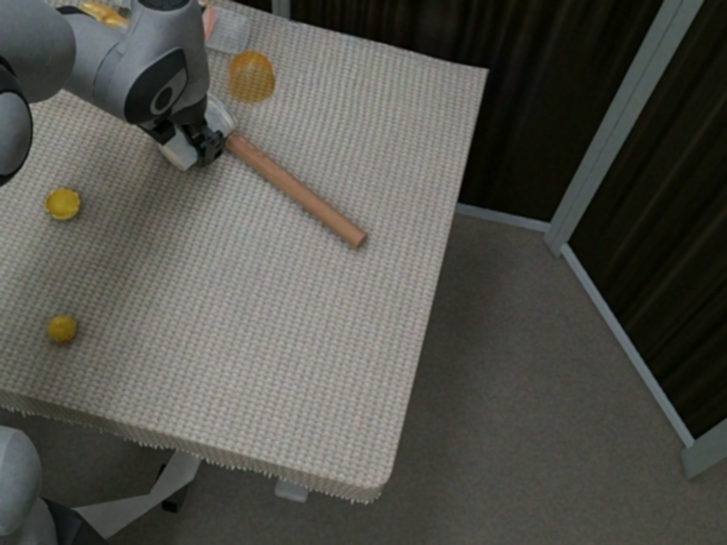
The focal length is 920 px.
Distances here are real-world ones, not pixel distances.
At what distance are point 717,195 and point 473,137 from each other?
541 millimetres

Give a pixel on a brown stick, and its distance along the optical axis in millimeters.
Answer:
(307, 194), 1358 millimeters

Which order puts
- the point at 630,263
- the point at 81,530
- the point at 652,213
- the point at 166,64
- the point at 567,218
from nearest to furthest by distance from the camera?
the point at 166,64 → the point at 81,530 → the point at 652,213 → the point at 630,263 → the point at 567,218

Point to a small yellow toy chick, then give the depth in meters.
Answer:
(60, 333), 1.235 meters

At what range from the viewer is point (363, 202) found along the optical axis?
139.3 centimetres

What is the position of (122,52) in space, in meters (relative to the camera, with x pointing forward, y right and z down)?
(1.086, -0.285, -0.260)

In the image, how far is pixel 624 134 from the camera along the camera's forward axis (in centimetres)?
175.7

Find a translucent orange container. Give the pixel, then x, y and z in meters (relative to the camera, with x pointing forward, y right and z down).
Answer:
(254,83), at (1.426, -0.170, -0.293)

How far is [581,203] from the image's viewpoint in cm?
200.2

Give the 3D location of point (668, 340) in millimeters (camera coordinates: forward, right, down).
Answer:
(1899, 632, 140)

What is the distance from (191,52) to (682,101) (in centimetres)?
87.2

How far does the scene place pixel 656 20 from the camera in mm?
1542

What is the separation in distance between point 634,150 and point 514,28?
1.129 feet

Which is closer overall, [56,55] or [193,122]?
[56,55]

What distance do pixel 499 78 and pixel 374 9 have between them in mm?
278

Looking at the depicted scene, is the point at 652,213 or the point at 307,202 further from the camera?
the point at 652,213

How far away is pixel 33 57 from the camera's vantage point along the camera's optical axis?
0.844 metres

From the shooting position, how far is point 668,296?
184.0 centimetres

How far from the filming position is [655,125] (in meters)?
1.669

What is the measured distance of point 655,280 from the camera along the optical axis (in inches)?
73.34
